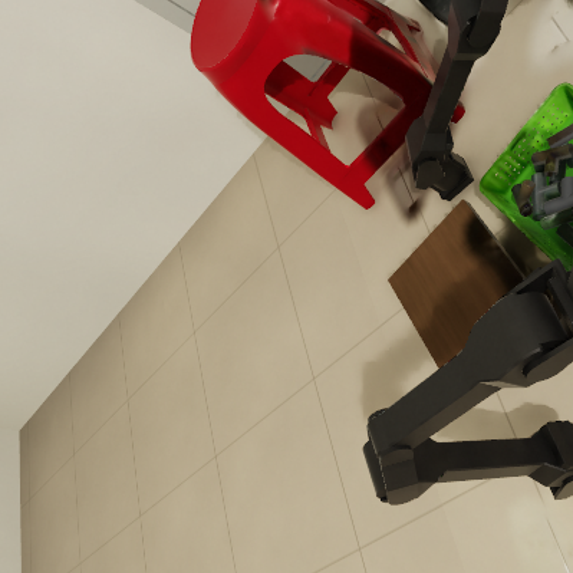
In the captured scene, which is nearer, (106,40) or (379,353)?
(379,353)

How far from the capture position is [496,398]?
1.102 metres

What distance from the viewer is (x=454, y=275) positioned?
109.6 centimetres

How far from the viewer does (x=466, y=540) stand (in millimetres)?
1065

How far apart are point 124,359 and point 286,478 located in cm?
93.3

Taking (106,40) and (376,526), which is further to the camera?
(106,40)

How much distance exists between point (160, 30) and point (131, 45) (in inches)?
2.85

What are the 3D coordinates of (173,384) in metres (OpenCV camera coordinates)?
(-0.321, 0.282, 1.920)

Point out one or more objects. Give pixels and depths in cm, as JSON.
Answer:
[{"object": "red plastic stool", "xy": [254, 15], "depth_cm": 116.3}]

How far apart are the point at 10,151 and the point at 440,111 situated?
1117mm

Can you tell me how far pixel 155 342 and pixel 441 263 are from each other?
1.160m

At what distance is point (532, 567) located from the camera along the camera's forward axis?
966 mm

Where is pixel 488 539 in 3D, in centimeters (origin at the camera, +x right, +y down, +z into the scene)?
(32.6, 40.6, 103.4)

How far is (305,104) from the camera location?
1.601 m

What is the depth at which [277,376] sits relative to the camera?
156.4cm

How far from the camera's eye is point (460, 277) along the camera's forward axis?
42.73 inches

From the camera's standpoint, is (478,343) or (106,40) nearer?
(478,343)

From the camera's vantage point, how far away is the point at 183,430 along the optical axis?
1.816 meters
